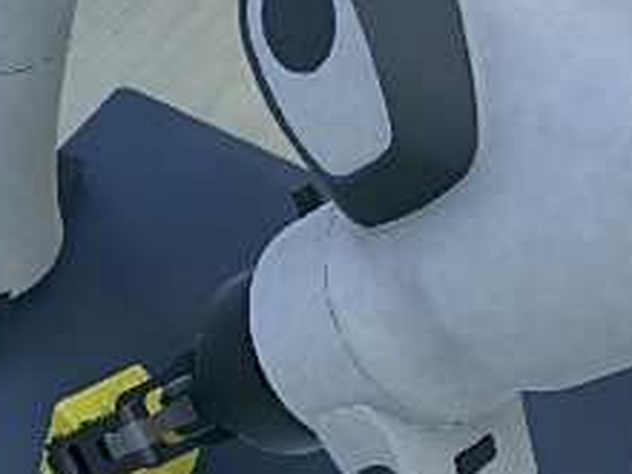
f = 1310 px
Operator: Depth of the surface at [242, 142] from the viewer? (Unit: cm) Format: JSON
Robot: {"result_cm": 88}
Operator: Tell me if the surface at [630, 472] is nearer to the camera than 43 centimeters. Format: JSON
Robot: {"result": false}
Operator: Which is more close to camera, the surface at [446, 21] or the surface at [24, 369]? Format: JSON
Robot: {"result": "surface at [446, 21]"}
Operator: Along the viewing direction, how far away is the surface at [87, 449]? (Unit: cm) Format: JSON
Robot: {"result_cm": 50}
